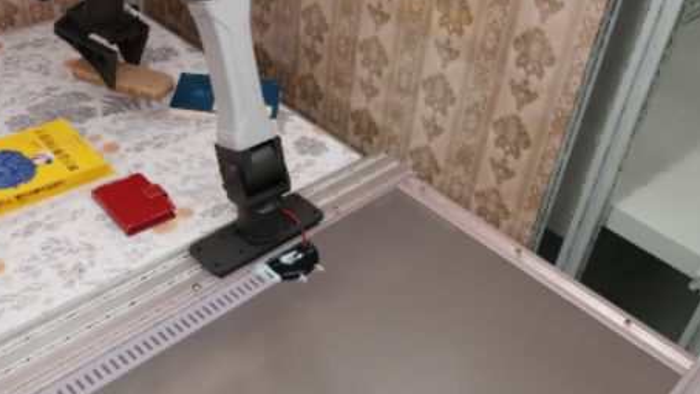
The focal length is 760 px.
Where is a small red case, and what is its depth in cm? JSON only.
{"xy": [147, 204], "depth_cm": 108.7}
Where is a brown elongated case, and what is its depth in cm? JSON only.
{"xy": [139, 82], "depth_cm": 119.7}
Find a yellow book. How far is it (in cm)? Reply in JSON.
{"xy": [40, 159], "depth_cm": 111.6}
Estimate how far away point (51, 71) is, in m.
1.364
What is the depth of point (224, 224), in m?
1.099
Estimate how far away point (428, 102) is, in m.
1.187
